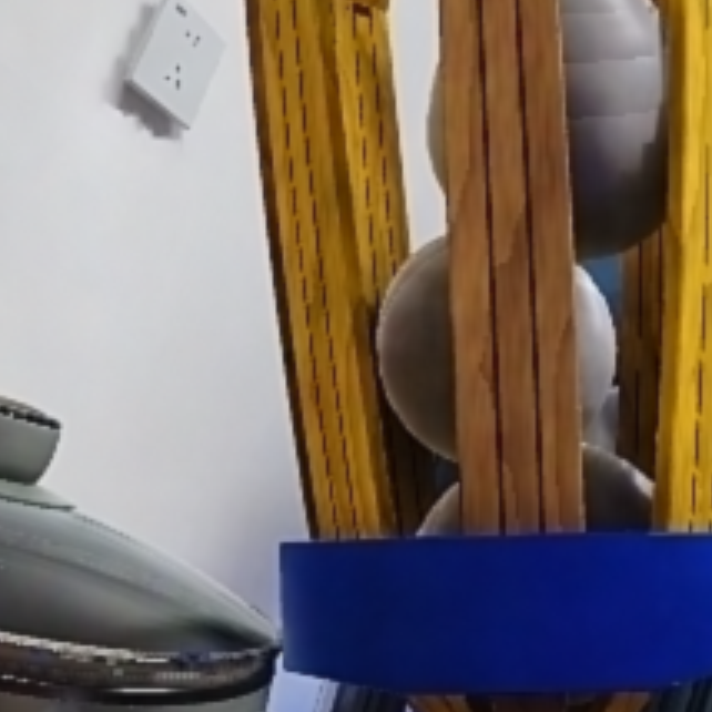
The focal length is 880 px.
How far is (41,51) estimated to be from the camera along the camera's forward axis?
1.908ft

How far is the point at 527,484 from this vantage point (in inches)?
3.40

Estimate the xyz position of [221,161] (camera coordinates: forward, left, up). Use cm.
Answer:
(79.5, 12.5, 18.0)

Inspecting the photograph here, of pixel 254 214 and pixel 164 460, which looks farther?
pixel 254 214

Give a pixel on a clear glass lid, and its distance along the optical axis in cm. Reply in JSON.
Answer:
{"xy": [44, 597], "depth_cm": 21.0}

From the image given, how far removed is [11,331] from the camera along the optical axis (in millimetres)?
615

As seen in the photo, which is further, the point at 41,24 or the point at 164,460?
the point at 164,460

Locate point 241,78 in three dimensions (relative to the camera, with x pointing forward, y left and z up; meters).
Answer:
(0.790, 0.109, 0.258)

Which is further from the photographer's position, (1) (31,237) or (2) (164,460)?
(2) (164,460)

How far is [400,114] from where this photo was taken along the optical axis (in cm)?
108.1

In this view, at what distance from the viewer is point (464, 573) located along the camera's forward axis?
0.084 m

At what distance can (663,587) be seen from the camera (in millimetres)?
81

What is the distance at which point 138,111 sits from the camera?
0.684 meters

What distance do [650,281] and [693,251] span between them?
49 mm

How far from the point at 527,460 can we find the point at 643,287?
64 mm

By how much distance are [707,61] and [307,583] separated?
0.253ft

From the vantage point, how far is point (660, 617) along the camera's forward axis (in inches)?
3.17
